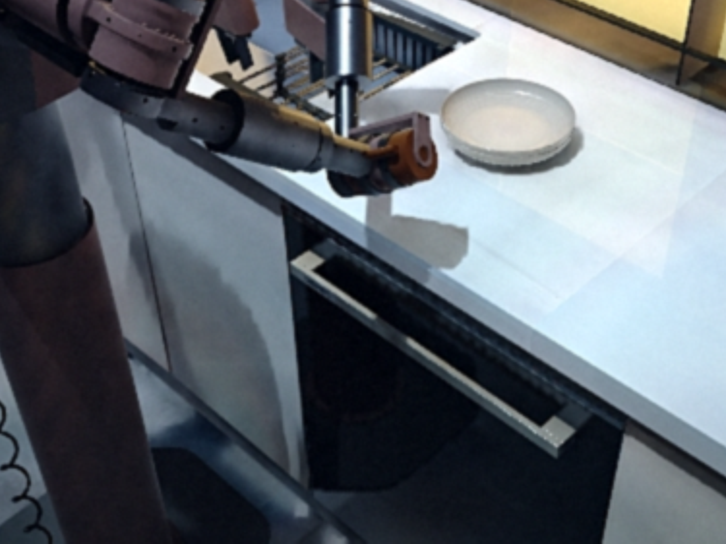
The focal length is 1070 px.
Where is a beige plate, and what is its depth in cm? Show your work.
Location: (473, 117)
Endpoints: (441, 117), (574, 117)
Span in pixels = 574 − 441 = 133 px
Actual span ≈ 18.9 cm
Depth = focal length × actual span / span in pixels = 1070 × 18.9 / 133 = 152.1 cm
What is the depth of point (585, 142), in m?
1.534
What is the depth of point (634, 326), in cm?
124.5
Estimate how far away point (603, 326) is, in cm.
124.5
